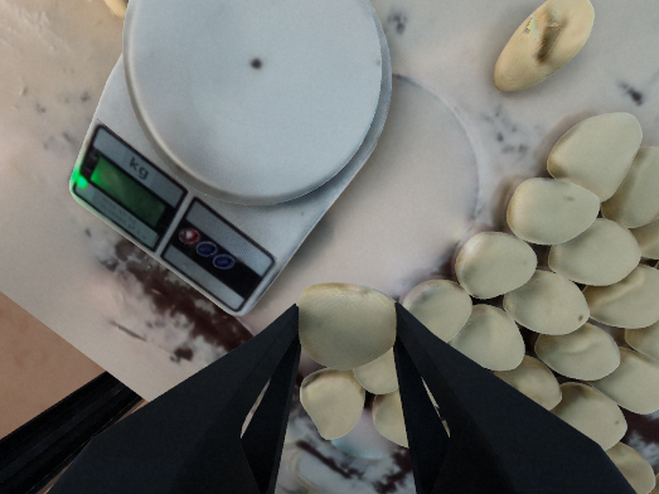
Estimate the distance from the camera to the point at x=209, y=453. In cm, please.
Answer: 4.4 cm
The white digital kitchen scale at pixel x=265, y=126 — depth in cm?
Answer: 13.9 cm
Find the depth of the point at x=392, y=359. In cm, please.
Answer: 16.7 cm
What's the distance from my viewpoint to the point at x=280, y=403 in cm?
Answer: 8.8 cm
